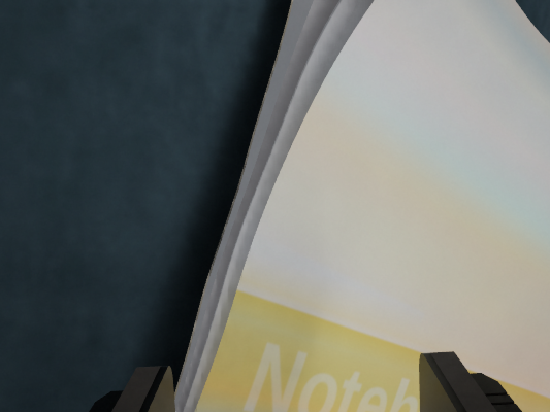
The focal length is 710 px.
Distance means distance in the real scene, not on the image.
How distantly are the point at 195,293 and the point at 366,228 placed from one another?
0.172ft

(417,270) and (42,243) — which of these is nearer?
(42,243)

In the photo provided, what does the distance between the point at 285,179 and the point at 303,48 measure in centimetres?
3.8

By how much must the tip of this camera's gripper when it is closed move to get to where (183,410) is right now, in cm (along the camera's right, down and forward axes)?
(-2.7, 0.7, 2.4)

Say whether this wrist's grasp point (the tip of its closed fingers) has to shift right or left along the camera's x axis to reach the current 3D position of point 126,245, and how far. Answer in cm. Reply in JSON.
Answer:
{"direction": "left", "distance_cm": 4.4}

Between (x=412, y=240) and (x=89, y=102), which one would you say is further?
(x=412, y=240)

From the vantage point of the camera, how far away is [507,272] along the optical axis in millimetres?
246

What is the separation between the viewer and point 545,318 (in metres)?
0.270

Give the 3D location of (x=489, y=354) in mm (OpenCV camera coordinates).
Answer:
(77, 53, 252)

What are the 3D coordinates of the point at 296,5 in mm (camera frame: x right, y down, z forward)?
(6, -55, 194)

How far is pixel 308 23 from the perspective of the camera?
18.8 centimetres

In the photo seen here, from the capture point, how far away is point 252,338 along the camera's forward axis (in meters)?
0.180

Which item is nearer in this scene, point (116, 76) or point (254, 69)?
point (116, 76)

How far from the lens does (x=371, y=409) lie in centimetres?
21.5

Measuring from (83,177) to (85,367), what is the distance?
0.050 m

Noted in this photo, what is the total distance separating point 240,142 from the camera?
0.681 feet

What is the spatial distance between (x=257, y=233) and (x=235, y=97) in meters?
0.050

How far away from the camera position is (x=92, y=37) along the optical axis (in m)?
0.179

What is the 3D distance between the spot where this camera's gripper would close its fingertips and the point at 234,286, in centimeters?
3.9

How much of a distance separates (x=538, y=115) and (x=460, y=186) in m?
0.043

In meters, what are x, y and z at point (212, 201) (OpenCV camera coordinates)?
(-0.018, -0.001, 0.204)

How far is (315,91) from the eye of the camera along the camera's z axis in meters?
0.181

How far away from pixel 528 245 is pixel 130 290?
5.57 inches

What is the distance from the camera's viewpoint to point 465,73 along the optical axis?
0.206 metres
